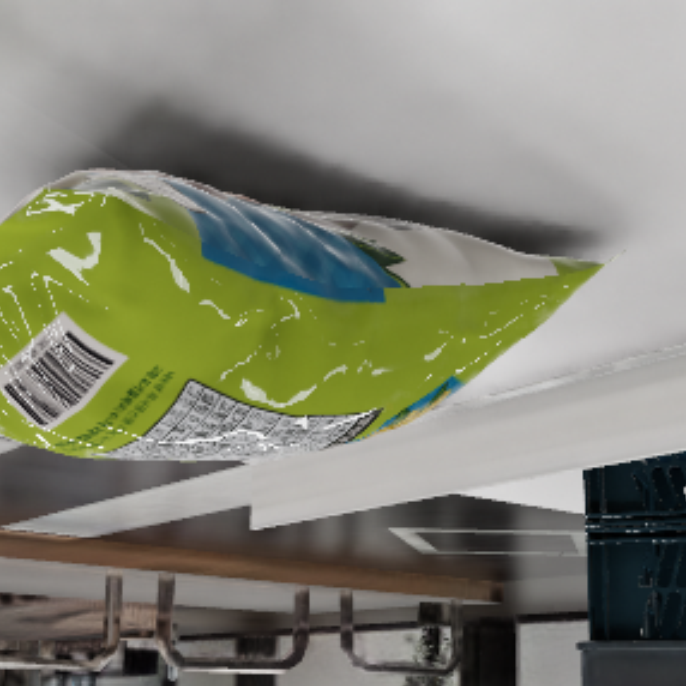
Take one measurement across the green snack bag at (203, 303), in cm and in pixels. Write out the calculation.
Physical size ≈ 7.4 cm
Edge pixels: (181, 460), (219, 191)
Apparent size = sqrt((219 - 181)^2 + (460 - 191)^2) = 272 px
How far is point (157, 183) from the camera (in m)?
0.30
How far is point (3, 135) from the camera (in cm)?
33.4
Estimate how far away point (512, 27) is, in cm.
27.6
